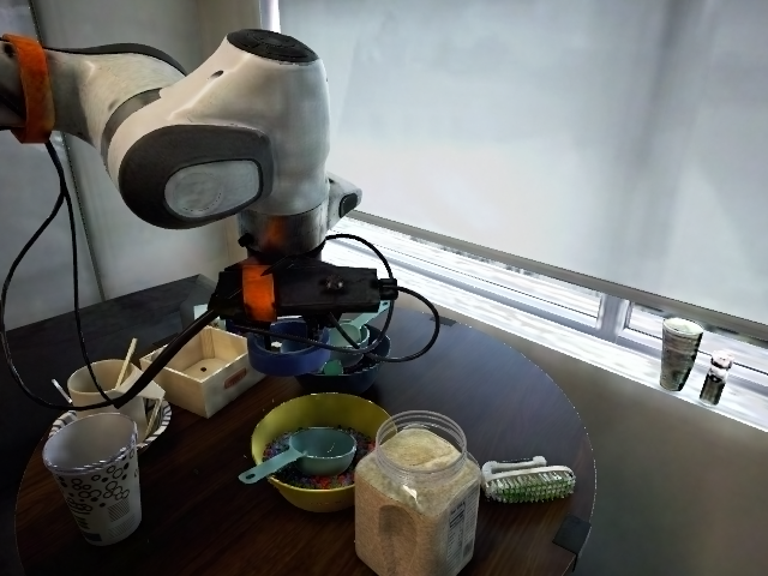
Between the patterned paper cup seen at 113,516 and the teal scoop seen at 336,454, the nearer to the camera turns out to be the patterned paper cup.
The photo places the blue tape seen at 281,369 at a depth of 593 millimetres.
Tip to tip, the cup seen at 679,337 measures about 162 millimetres.
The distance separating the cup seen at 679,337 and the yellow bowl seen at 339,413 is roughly 779 millimetres.
